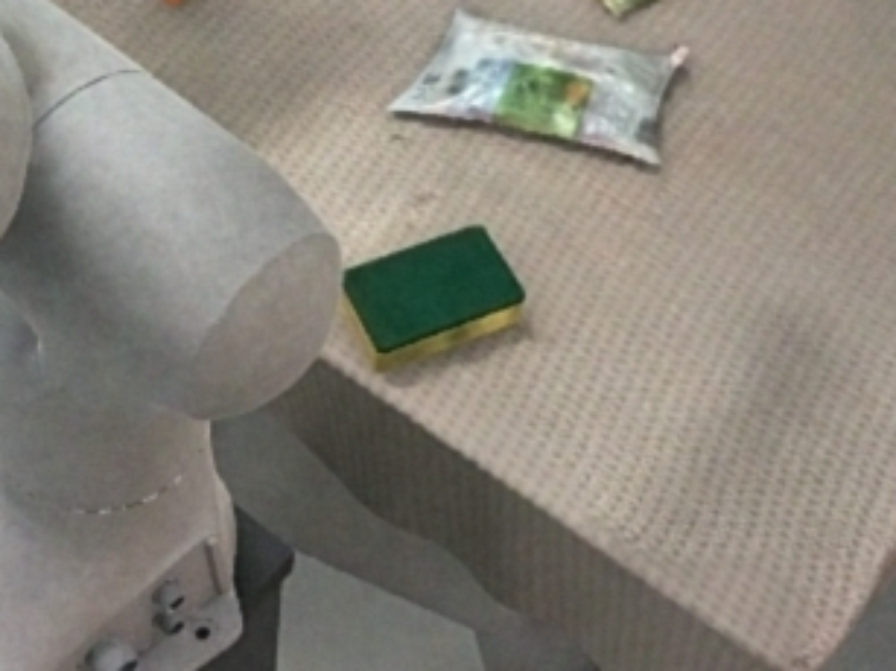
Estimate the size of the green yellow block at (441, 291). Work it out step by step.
Actual size ≈ 11.2 cm
Endpoints: (350, 326), (510, 266)
Apparent size = √((510 - 350)² + (326 - 266)²) = 171 px
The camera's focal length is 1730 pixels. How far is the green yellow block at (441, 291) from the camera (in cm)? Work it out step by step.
Depth = focal length × actual size / apparent size = 1730 × 11.2 / 171 = 113.3 cm
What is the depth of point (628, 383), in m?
1.123
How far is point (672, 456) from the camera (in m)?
1.094
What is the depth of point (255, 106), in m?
1.226
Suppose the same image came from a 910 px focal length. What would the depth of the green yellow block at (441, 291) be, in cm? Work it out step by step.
Depth = focal length × actual size / apparent size = 910 × 11.2 / 171 = 59.6 cm
